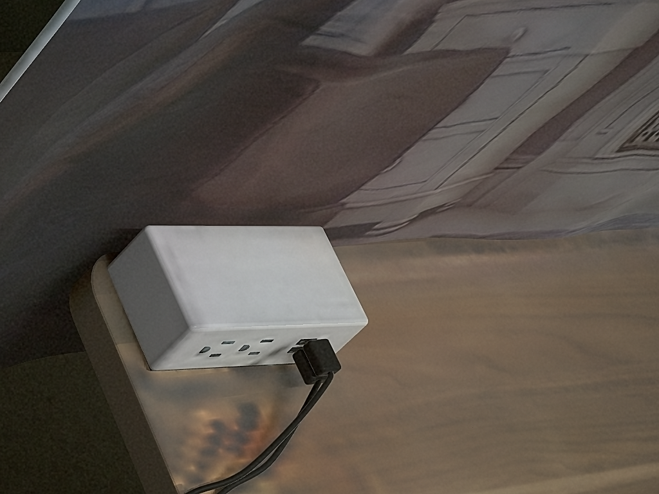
<question>The surface at [498, 372] — depth? Roughly is fine. Answer in a sentence.</question>
<answer>The range from the camera to the surface at [498, 372] is 152 cm.</answer>
<question>How far away does the surface at [284, 265] sit from the point where this was shot? Roughly is fine. Answer in a sentence.</question>
<answer>The estimated depth of the surface at [284, 265] from the camera is 137 cm.</answer>
<question>Find the distance between the white power outlet box at pixel [167, 293] and the camera. Roughly is fine. Answer in a sentence.</question>
<answer>The distance between the camera and the white power outlet box at pixel [167, 293] comes out to 130 cm.</answer>
